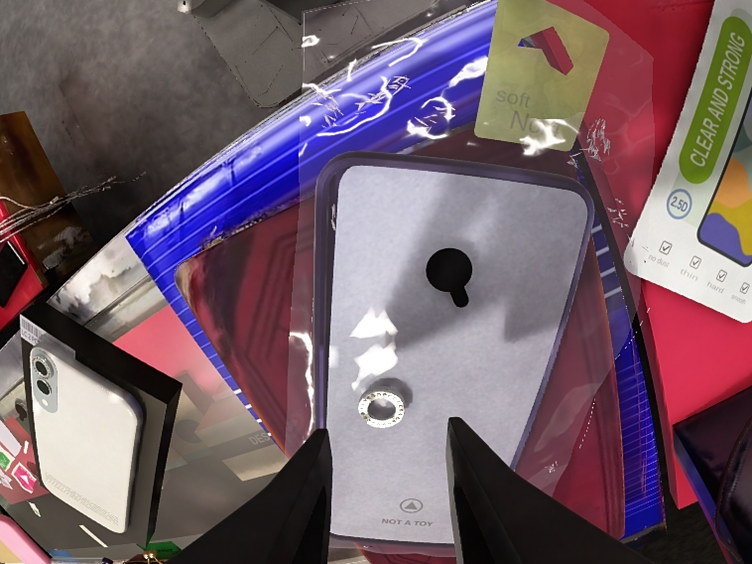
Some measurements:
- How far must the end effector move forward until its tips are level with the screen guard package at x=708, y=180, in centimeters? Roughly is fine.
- About 6 cm.
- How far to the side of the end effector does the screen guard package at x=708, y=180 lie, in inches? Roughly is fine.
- 5 in to the right.
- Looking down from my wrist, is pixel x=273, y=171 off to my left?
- Yep.
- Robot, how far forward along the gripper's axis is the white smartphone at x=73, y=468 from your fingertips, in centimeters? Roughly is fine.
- About 6 cm.
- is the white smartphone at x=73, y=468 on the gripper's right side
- Nope.
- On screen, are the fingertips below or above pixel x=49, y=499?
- Above.
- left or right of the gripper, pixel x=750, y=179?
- Right.
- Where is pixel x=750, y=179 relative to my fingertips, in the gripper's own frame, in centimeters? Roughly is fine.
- 15 cm to the right, 7 cm up, 6 cm forward.
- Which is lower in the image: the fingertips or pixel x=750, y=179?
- The fingertips.
